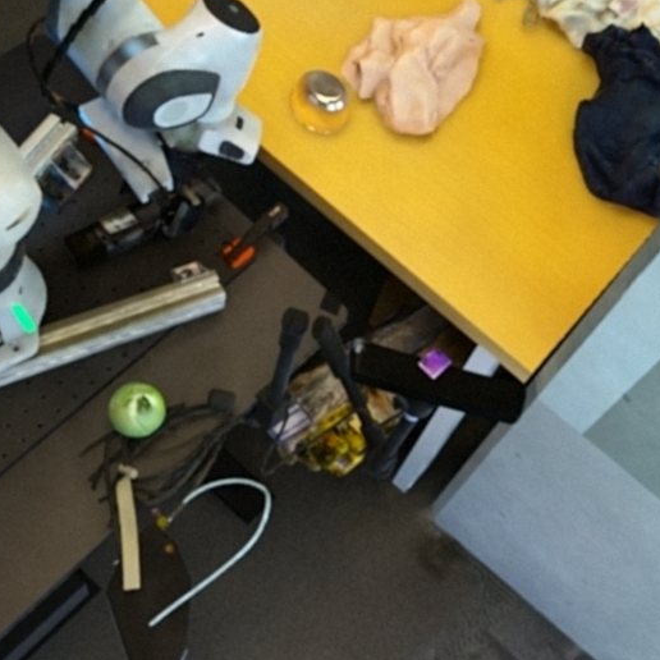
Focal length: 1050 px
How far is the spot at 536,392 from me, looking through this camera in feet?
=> 4.8 feet
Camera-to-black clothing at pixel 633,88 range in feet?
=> 5.1 feet
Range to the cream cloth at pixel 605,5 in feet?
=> 5.5 feet
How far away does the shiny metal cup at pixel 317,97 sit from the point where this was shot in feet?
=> 4.8 feet
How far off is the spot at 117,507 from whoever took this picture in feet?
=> 4.1 feet
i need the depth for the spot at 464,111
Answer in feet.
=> 5.2 feet
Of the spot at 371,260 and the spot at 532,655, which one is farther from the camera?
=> the spot at 371,260
